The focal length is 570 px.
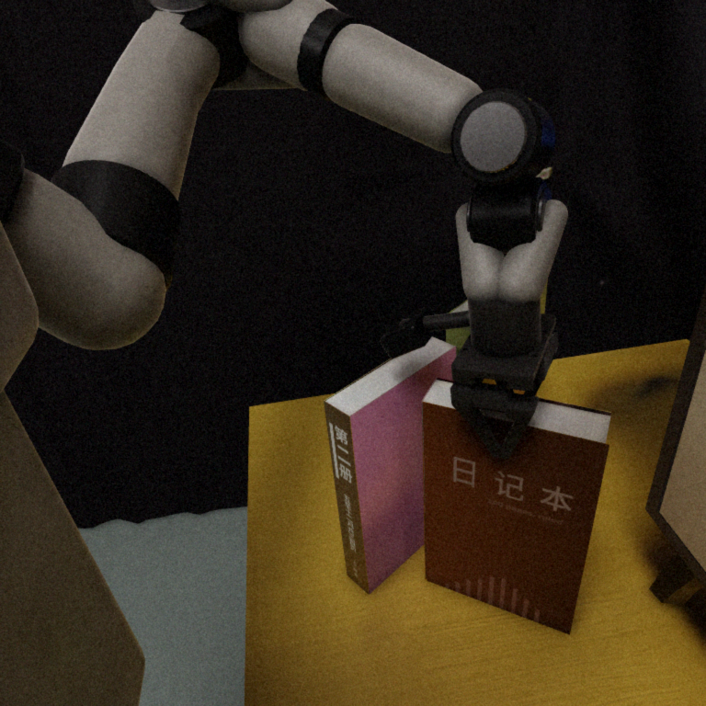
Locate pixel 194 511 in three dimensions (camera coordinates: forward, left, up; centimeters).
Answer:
(178.1, 49.8, -49.8)

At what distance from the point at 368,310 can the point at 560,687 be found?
39.46 inches

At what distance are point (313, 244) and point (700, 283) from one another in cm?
79.5

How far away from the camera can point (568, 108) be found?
1193mm

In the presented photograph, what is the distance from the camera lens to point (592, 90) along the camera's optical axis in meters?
1.145

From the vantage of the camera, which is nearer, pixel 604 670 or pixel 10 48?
pixel 604 670

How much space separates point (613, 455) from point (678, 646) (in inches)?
11.09

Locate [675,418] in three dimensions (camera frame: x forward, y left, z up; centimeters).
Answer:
(51.1, -29.0, -5.9)

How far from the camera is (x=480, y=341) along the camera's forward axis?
18.12 inches

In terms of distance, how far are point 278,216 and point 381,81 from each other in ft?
2.979

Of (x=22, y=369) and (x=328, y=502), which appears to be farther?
(x=22, y=369)

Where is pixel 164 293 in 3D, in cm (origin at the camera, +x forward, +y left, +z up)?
(38.3, 12.7, 4.0)

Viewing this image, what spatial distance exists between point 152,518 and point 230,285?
0.869 meters

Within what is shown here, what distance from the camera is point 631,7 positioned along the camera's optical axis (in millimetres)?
1008

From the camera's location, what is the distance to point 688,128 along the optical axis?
3.124 feet

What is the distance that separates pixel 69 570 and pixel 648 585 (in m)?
0.605

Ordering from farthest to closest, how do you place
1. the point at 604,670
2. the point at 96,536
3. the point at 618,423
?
1. the point at 96,536
2. the point at 618,423
3. the point at 604,670

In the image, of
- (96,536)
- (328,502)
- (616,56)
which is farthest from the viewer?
(96,536)

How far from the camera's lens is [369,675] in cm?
58.7

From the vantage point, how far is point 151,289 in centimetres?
36.5

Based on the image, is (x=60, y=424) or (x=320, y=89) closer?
(x=320, y=89)

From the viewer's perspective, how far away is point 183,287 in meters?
1.377

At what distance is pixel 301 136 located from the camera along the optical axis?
1204mm
